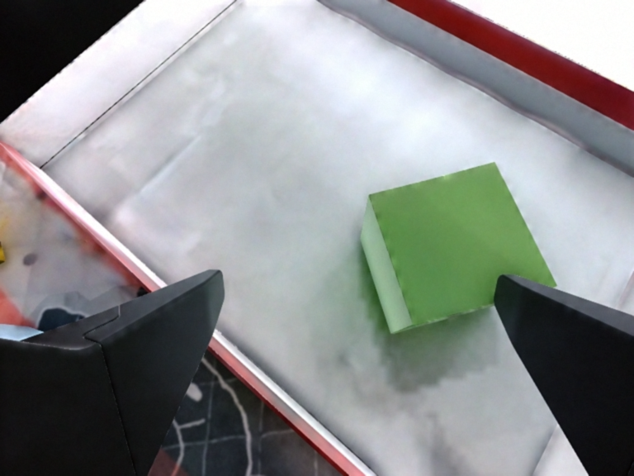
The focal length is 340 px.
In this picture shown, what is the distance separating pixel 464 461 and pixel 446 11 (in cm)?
27.1

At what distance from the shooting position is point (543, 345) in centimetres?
8.5

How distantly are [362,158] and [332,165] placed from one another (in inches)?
0.83

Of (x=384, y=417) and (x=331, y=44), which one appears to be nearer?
(x=384, y=417)

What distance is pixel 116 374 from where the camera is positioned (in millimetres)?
64

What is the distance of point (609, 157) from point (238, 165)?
240 mm

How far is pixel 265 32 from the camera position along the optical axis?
27.0 cm

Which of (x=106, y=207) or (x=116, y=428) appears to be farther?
(x=106, y=207)

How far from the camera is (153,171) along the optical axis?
0.234m

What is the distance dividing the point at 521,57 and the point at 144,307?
0.258m

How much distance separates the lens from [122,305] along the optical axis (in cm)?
7.7

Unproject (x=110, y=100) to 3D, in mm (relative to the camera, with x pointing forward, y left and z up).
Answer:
(247, 149, 99)

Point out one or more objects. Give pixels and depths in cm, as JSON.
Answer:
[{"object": "green cube", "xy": [432, 231], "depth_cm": 14.7}]

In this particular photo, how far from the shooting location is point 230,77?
257 millimetres

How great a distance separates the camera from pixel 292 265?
207 mm

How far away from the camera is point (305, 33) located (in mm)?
268

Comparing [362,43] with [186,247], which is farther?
[362,43]

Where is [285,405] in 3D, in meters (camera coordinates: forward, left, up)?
(0.156, 0.014, -0.076)
